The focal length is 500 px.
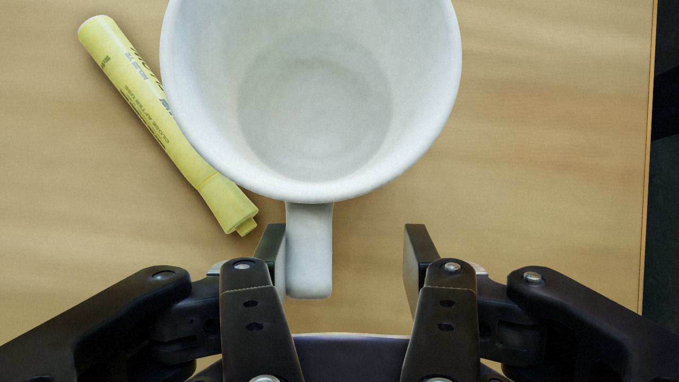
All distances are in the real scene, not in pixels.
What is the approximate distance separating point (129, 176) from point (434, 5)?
6.43 inches

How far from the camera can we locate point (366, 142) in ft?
0.78

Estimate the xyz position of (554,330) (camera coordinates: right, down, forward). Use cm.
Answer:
(5.4, 3.5, 12.4)

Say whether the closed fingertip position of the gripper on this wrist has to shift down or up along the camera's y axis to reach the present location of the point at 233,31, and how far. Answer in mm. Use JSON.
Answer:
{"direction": "up", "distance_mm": 84}

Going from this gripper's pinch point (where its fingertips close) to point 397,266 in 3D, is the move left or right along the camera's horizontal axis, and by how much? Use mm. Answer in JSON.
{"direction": "right", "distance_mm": 26}

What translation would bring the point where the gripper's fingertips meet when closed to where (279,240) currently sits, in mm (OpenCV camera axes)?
(-20, -5, -23)

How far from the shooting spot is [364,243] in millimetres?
242

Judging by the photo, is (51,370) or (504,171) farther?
(504,171)

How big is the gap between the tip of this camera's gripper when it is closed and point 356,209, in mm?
69

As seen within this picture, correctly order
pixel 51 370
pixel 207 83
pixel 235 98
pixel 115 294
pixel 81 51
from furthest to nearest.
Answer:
1. pixel 81 51
2. pixel 235 98
3. pixel 207 83
4. pixel 115 294
5. pixel 51 370

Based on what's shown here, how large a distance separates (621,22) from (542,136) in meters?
0.07

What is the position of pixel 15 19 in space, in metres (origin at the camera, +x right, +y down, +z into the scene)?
(-0.160, -0.084, 0.244)

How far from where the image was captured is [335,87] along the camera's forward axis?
241mm

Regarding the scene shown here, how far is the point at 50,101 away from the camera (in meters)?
0.24

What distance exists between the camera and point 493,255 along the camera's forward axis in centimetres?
24.4

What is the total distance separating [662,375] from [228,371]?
70 mm

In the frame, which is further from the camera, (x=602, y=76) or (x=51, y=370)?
(x=602, y=76)

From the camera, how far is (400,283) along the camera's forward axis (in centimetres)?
24.1

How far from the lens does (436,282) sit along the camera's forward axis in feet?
0.39

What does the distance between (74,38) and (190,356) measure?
193 millimetres

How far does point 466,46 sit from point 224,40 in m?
0.12

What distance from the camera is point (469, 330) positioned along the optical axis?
8.9 centimetres

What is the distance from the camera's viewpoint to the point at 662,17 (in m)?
1.03

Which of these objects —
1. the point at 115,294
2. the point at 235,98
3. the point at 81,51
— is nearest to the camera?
the point at 115,294

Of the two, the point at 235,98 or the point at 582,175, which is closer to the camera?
the point at 235,98

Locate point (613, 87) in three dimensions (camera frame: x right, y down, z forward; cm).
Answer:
(13.9, -5.2, 25.2)

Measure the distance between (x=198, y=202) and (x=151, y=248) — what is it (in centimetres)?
3.1
